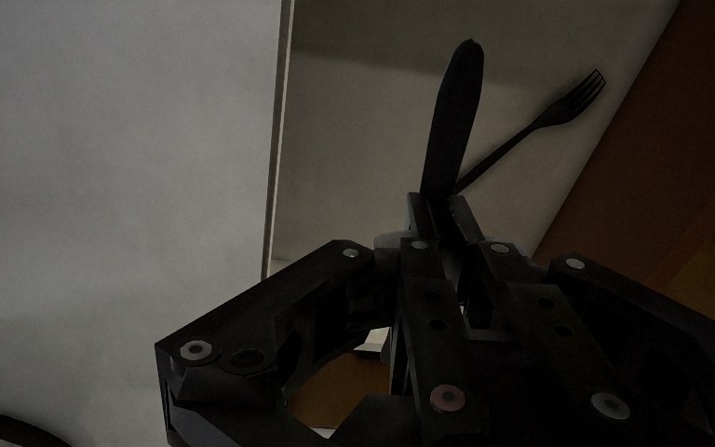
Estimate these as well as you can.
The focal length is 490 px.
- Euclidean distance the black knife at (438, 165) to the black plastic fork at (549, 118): 25.0 cm
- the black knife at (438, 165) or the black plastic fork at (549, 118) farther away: the black plastic fork
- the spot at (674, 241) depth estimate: 30.5 cm
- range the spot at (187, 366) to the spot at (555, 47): 34.2 cm
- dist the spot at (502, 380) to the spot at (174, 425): 6.2 cm
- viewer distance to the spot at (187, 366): 8.4 cm
